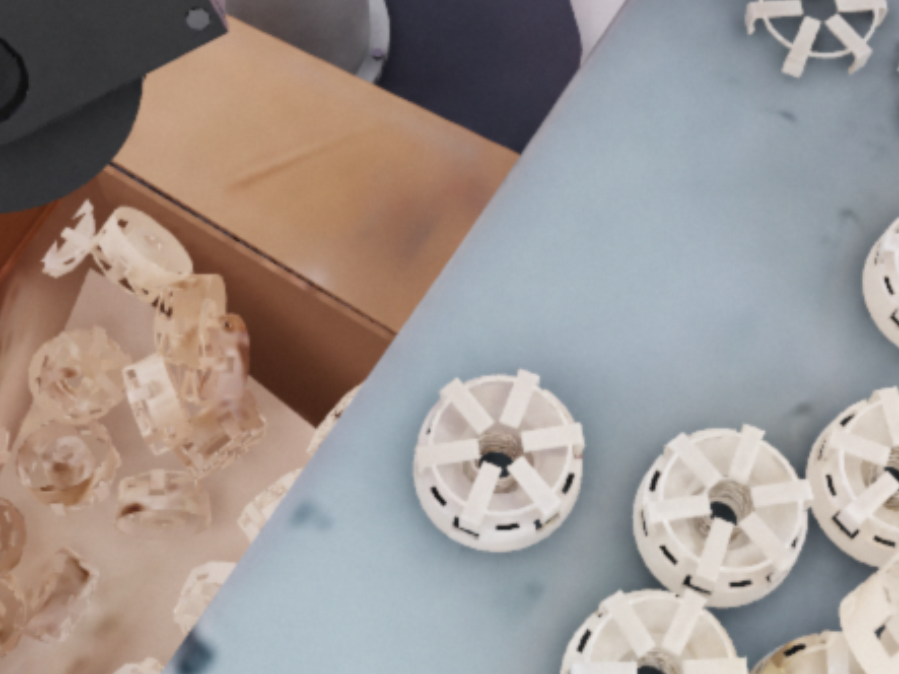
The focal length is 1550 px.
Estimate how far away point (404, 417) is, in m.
0.621
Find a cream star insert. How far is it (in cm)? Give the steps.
Position in the image: (433, 453)
Edges: (418, 463), (582, 438)
Apparent size = √((582 − 418)² + (463 − 438)²) = 166 px
Real size ≈ 6.3 cm
Depth = focal length × real size / apparent size = 1550 × 6.3 / 166 = 58.8 cm
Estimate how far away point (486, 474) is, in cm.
58.1
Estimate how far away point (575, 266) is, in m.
0.655
